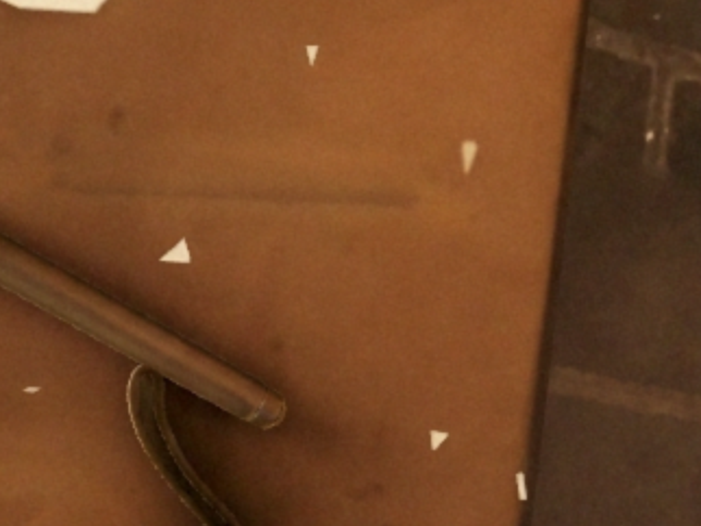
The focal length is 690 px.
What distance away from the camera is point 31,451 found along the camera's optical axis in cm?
20.2

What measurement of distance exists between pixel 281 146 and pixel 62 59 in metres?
0.080

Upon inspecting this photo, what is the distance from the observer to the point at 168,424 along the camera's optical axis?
21.0 centimetres

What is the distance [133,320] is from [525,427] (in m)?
0.153

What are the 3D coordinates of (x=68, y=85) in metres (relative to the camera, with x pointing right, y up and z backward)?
(-0.095, 0.059, -0.219)

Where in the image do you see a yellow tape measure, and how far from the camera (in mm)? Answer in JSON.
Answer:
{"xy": [144, 396], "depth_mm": 209}

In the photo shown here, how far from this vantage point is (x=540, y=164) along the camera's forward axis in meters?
0.287

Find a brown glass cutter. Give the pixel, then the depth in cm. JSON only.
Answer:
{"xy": [42, 283], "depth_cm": 19.6}

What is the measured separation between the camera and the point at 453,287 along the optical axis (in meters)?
0.265

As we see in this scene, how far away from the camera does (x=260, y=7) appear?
249mm

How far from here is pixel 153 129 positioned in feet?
0.750

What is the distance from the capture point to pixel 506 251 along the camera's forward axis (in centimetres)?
27.6

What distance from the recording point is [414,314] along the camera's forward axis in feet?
0.846

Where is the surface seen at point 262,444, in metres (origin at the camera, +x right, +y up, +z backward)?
(-0.031, -0.062, -0.231)
